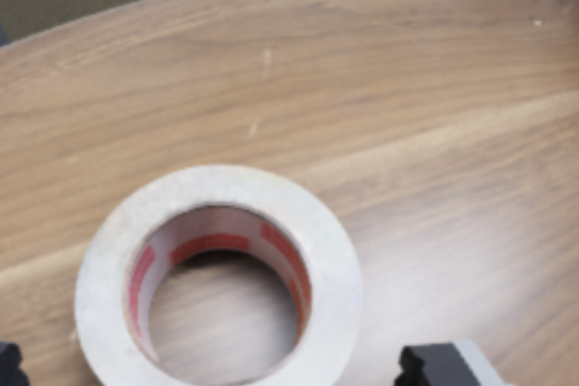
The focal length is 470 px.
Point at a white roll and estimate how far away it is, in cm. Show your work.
Position in the image: (143, 257)
Edges: (93, 237), (347, 364)
Apparent span = √((347 − 93)² + (364 − 237)²) = 284 px
Actual span ≈ 6.6 cm
Distance = focal length × actual span ÷ apparent span = 470 × 6.6 ÷ 284 = 10.9 cm
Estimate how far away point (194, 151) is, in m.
0.15
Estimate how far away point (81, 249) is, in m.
0.14
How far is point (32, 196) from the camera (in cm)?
14.8
